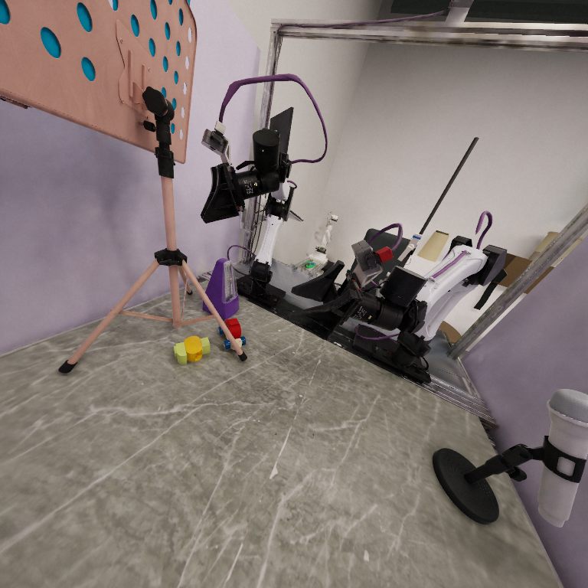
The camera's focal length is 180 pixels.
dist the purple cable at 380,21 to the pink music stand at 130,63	0.733 meters
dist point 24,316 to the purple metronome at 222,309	0.432 meters
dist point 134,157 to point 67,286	0.381 meters
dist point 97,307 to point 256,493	0.652 meters
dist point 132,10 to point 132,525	0.716 meters
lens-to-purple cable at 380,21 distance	0.540 meters
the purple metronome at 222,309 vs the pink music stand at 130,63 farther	the purple metronome
